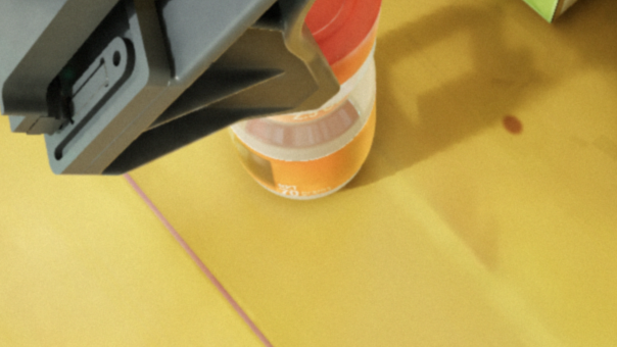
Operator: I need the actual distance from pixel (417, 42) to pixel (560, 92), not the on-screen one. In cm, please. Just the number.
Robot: 6
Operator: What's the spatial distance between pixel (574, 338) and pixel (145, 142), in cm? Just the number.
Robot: 20
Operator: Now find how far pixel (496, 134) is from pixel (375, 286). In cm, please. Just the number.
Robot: 8
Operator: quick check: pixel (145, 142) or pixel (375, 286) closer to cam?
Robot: pixel (145, 142)
